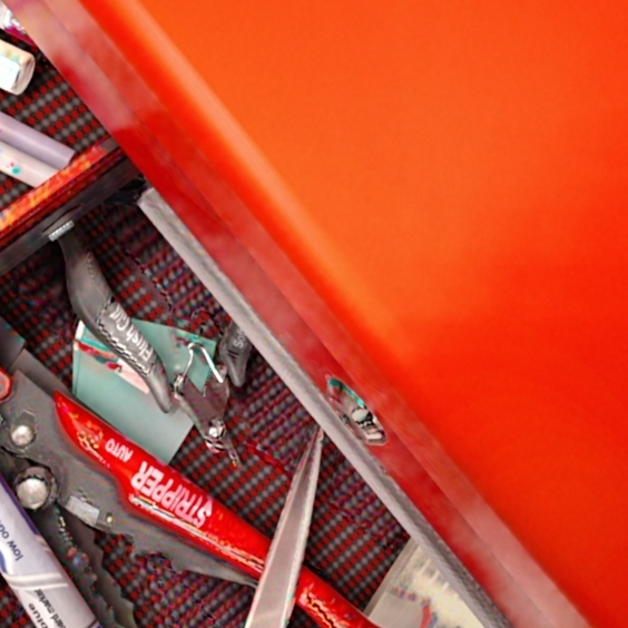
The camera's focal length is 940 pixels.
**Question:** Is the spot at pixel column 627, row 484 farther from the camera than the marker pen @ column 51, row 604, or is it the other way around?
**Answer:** the marker pen @ column 51, row 604

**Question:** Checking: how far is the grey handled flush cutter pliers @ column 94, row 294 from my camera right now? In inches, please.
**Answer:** 12.5 in

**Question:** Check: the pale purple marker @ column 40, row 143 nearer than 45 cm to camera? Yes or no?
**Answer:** yes

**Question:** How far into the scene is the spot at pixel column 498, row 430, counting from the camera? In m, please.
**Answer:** 0.181 m

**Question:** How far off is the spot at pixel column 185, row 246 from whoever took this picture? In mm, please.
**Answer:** 262 mm

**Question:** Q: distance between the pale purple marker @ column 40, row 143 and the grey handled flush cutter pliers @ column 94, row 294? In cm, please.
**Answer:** 5.9 cm

